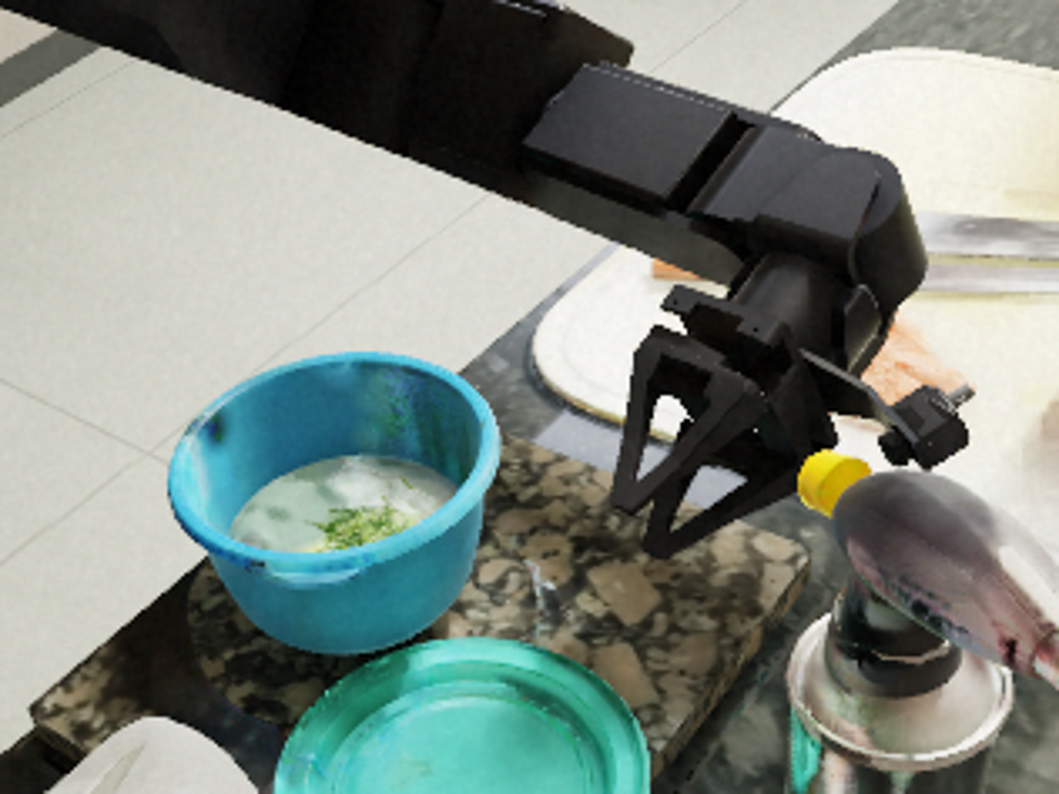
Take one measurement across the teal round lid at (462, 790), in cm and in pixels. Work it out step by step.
Actual size ≈ 17.3 cm
Edge pixels: (275, 790), (650, 790)
Apparent size = 650 − 275 = 375 px
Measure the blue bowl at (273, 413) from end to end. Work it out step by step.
Actual size ≈ 15.5 cm
Edge pixels: (170, 502), (482, 502)
Apparent size = 482 − 170 = 312 px
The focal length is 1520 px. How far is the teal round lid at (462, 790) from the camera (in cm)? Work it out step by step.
Depth = focal length × actual size / apparent size = 1520 × 17.3 / 375 = 70.1 cm
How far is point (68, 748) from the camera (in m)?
0.790
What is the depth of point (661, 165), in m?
0.772
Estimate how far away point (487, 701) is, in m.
0.752
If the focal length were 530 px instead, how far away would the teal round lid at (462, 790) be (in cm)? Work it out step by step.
Depth = focal length × actual size / apparent size = 530 × 17.3 / 375 = 24.5 cm
